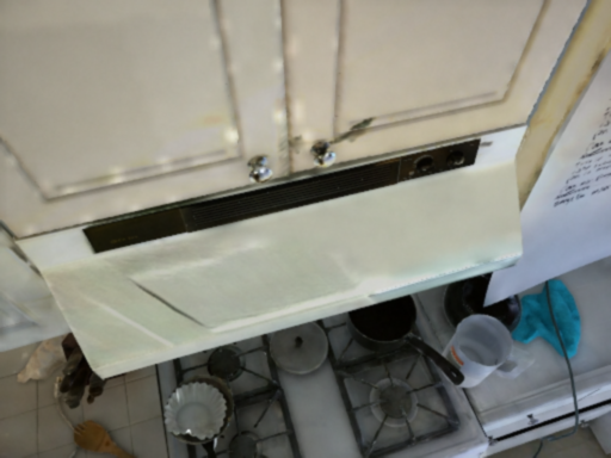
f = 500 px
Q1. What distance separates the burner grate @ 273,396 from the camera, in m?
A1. 1.27 meters

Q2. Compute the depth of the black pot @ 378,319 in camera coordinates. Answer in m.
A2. 1.38 meters

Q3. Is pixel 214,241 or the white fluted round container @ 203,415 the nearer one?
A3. Pixel 214,241

